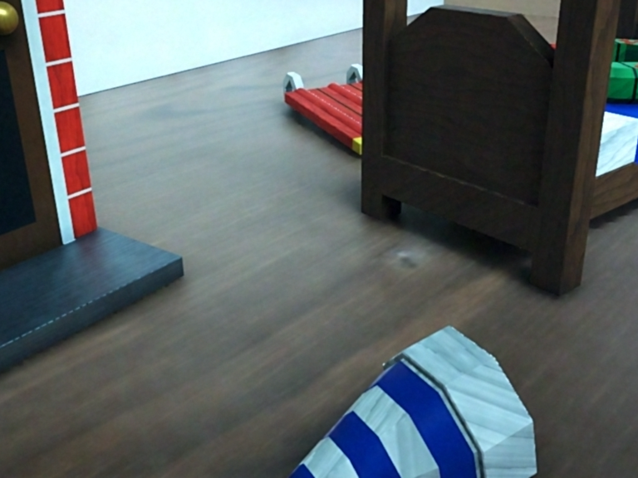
1. Let me know whether the spot at pixel [337, 124] is farther from the camera than 180mm.
[A] No [B] Yes
[B] Yes
2. Between the spot at pixel [177, 332] and the spot at pixel [231, 109], which is nearer the lens?
[A] the spot at pixel [177, 332] [B] the spot at pixel [231, 109]
[A] the spot at pixel [177, 332]
3. Between the spot at pixel [337, 124] and the spot at pixel [193, 358], what's the distance?
[A] 211mm [B] 558mm [C] 343mm [D] 908mm
[A] 211mm
4. I want to know how far the spot at pixel [193, 358] is from the camera.
[A] 340mm [B] 225mm
[B] 225mm
5. Which is the more distant of the spot at pixel [436, 80] and the spot at pixel [571, 95]?
[A] the spot at pixel [436, 80] [B] the spot at pixel [571, 95]
[A] the spot at pixel [436, 80]
6. Quick sanity check: the spot at pixel [530, 119] more than 510mm out from the camera?
[A] No [B] Yes
[A] No
7. I'm wondering how far the spot at pixel [436, 80] is from the spot at pixel [177, 332].
[A] 34mm [B] 65mm [C] 125mm
[C] 125mm
